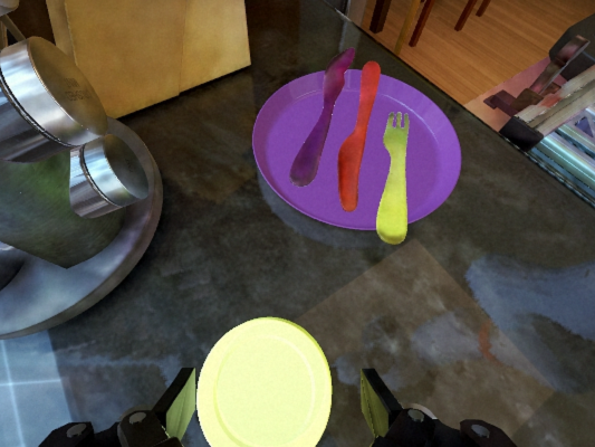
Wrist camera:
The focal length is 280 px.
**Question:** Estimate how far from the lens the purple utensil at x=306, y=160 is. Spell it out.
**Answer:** two hundred sixty-one millimetres

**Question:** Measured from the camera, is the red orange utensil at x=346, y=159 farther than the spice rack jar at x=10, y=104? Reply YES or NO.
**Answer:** YES

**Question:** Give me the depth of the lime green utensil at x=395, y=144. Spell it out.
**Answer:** two hundred sixty-nine millimetres

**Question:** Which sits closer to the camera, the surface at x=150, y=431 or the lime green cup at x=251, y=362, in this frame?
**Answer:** the surface at x=150, y=431

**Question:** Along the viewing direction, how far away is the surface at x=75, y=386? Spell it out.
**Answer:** one hundred eighty-one millimetres

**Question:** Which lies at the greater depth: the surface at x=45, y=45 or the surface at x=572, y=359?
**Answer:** the surface at x=572, y=359

